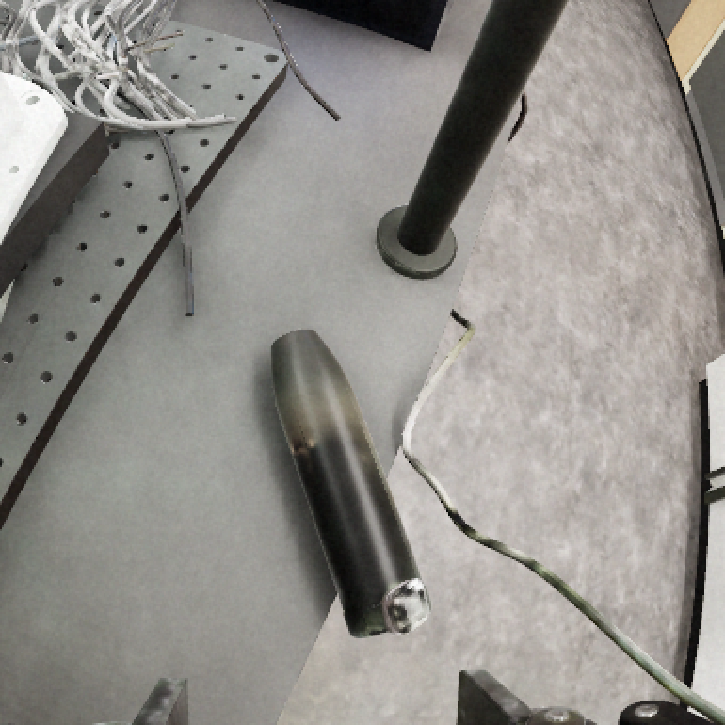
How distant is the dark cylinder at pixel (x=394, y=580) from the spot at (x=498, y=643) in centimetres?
101.1 cm
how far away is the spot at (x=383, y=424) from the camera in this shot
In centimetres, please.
31.9 cm
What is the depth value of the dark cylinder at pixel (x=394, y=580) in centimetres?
24.8 cm
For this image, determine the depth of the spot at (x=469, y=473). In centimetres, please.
124.3 cm
